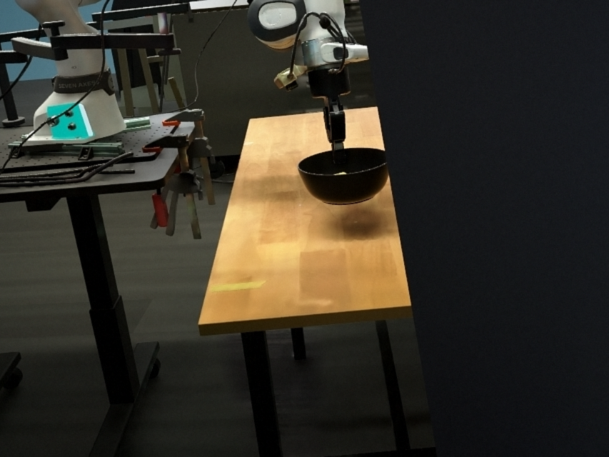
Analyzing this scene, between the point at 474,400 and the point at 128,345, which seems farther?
the point at 128,345

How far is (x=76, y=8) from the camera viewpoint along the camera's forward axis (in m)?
1.717

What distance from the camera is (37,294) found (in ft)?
10.131

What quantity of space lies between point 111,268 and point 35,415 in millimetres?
583

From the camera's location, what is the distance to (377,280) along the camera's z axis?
4.077 feet

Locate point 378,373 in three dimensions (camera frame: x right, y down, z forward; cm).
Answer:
(21.7, 42.2, 234.0)

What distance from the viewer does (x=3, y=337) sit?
278.9 cm

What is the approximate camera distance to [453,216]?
0.785 meters

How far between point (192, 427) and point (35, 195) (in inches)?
33.49

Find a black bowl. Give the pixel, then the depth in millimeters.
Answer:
(321, 166), 1521 millimeters

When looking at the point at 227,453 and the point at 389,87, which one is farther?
the point at 227,453

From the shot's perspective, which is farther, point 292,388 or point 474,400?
point 292,388

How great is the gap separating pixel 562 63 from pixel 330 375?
1.744 metres

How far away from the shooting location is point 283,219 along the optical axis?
1.523 m

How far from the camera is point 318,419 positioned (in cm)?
216.0

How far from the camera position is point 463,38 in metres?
0.719

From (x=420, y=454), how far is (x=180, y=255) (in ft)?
6.794

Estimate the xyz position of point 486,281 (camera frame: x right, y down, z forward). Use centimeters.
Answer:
(18.4, 5.4, 80.8)
